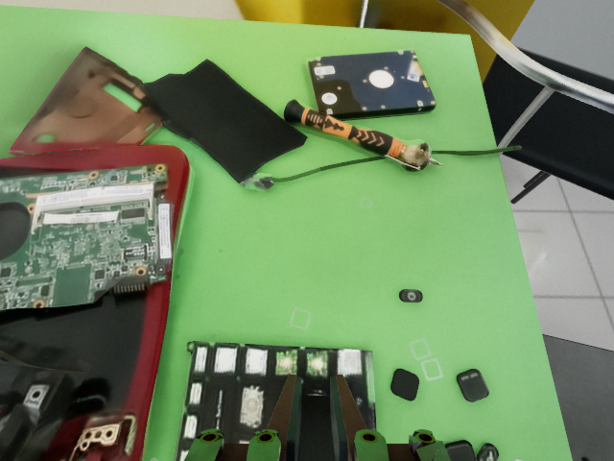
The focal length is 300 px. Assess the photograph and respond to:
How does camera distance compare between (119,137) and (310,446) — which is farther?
(119,137)

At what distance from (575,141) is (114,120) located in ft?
3.007

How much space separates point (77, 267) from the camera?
0.189 meters

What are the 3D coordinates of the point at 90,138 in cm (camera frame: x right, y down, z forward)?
(-16.6, -7.0, 23.6)

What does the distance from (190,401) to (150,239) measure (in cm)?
10.1

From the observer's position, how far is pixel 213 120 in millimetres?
256

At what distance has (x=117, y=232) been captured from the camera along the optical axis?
198 mm

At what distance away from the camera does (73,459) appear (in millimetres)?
146

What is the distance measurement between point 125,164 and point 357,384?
21.6 centimetres

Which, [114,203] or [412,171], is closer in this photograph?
[114,203]

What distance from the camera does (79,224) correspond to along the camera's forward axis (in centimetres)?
20.0

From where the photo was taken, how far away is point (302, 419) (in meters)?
0.161

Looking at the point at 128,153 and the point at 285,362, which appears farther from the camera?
the point at 128,153

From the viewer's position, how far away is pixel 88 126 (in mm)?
249

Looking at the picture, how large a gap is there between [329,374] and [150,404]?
0.325 feet

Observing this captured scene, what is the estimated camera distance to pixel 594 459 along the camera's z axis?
18.58 inches

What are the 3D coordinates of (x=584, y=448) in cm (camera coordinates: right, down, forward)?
(45.1, 35.5, 47.8)
